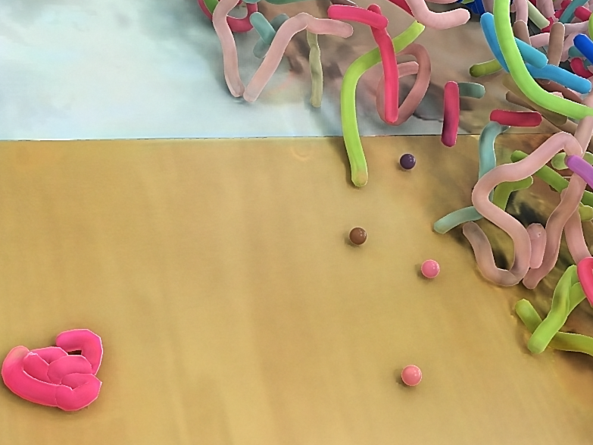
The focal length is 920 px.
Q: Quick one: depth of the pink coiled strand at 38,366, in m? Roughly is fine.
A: 0.30m
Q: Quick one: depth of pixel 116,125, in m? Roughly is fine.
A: 0.38m
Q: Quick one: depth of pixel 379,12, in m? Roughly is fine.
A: 0.41m
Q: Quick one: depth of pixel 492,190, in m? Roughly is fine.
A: 0.38m
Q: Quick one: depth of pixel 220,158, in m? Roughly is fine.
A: 0.39m
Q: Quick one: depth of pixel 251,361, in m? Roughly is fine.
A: 0.32m
